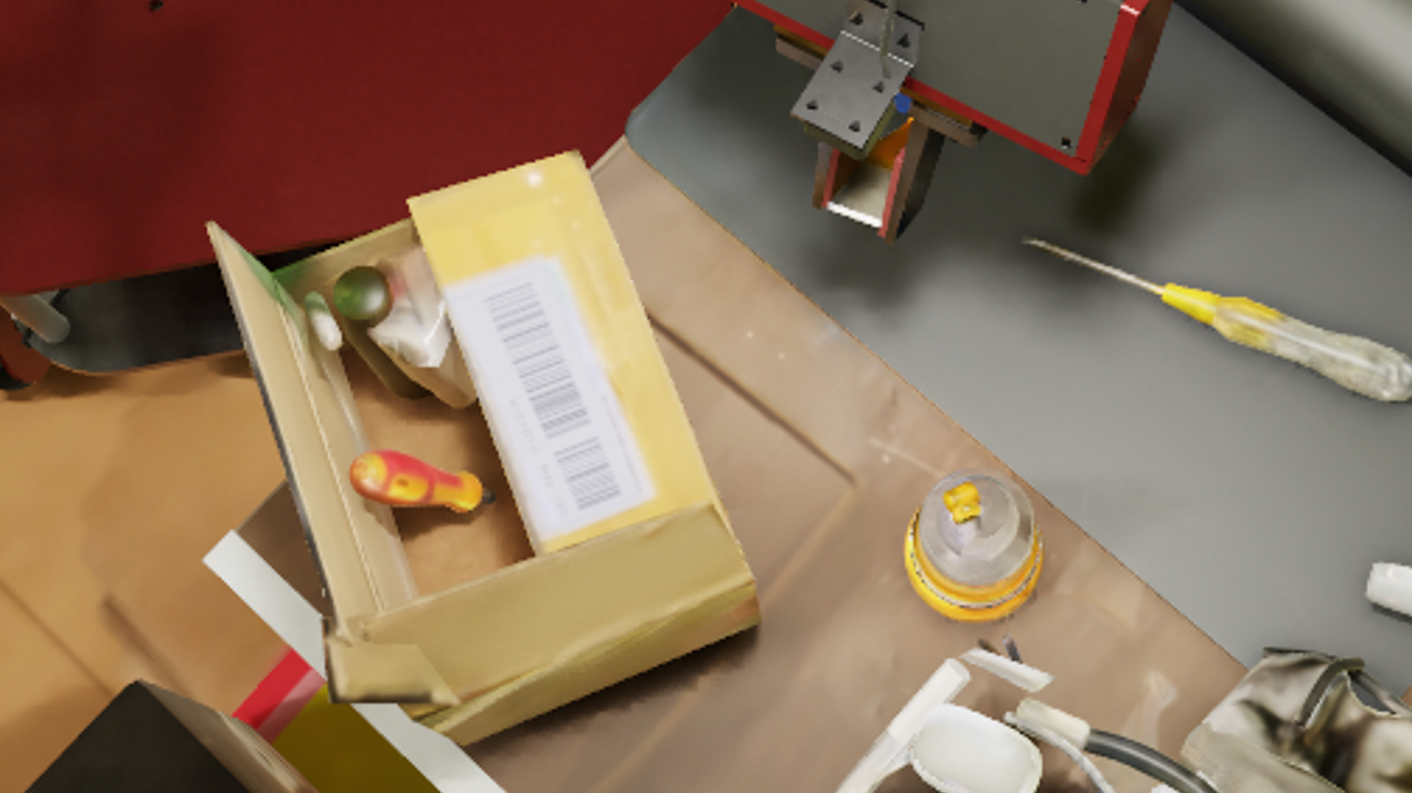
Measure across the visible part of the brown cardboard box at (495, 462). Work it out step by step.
True span ~ 20.3 cm
Opposite edges: (427, 193), (558, 706)
Apparent span = sqrt((558 - 427)**2 + (706 - 193)**2) = 529 px
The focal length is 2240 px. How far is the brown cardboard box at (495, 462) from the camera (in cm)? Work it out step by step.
Depth = focal length * true span / apparent span = 2240 * 20.3 / 529 = 86.0 cm
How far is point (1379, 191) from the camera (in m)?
0.957
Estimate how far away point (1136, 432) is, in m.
0.926
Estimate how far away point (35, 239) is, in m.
1.391
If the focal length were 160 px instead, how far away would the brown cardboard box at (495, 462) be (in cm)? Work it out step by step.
Depth = focal length * true span / apparent span = 160 * 20.3 / 529 = 6.1 cm
